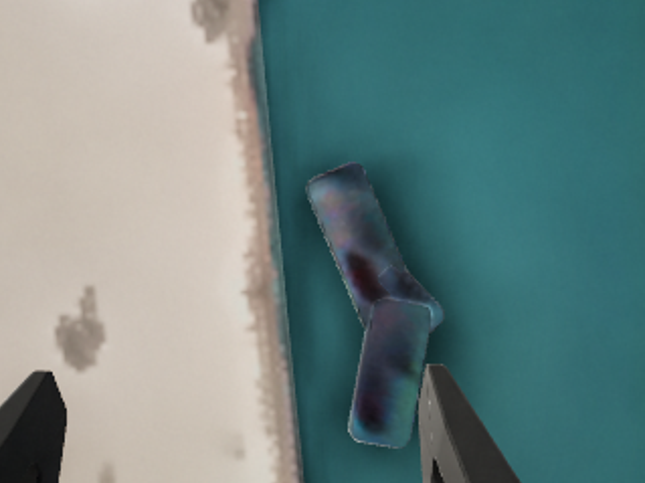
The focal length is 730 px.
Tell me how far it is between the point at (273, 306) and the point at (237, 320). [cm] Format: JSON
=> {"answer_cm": 1.0}
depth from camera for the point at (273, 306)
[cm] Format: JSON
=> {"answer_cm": 18.0}
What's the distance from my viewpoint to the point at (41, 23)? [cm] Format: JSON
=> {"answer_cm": 17.4}
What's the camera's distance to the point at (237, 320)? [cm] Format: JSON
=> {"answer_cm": 17.9}
